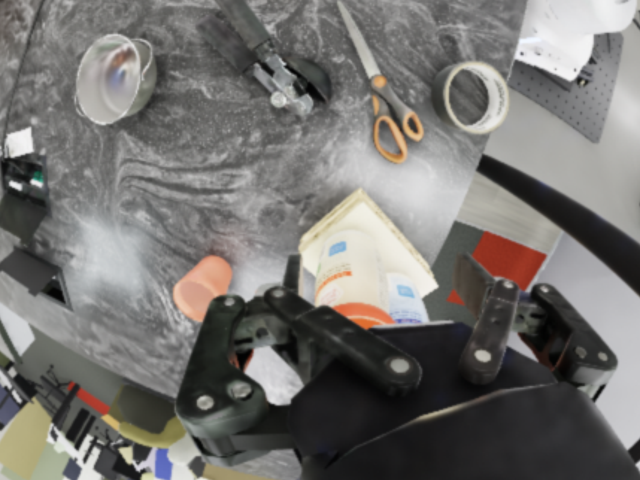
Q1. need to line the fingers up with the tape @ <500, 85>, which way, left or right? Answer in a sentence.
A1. The tape is positioned to the gripper's right.

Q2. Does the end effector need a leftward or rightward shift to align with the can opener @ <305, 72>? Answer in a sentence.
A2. With respect to the fingers, the can opener is located on the left.

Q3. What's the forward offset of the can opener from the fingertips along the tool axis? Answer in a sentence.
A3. The can opener lies ahead of the gripper tips, along the gripper axis, by 18.7 centimetres.

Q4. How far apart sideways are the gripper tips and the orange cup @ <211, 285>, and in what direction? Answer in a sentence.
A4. The left/right displacement of the orange cup @ <211, 285> relative to the tool tip is 18.1 centimetres to the left.

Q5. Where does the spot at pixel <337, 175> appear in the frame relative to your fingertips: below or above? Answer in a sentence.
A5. In the frame, the spot at pixel <337, 175> is above the fingertips.

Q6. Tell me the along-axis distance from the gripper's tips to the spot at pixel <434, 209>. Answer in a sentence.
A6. The axial distance from the jaws to the spot at pixel <434, 209> is 22.2 centimetres.

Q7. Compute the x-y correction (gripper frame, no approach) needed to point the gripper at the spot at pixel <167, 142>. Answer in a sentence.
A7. To line the gripper up with the spot at pixel <167, 142> in its own frame, it should move 24.9 centimetres to the left and 6.8 centimetres up.

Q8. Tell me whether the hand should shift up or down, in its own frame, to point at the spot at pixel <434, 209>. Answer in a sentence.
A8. To aim directly at the spot at pixel <434, 209>, the end effector must shift, in its own frame, down.

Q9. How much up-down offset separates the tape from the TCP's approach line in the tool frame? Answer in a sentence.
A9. The up/down move of the end effector in its own frame that lines it up with the tape is 14.1 centimetres up.

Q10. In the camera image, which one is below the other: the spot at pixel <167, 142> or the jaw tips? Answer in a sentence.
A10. In the camera image, the jaw tips are below the spot at pixel <167, 142>.

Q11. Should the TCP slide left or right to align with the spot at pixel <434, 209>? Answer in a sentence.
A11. Measured against the claw, the spot at pixel <434, 209> lies right.

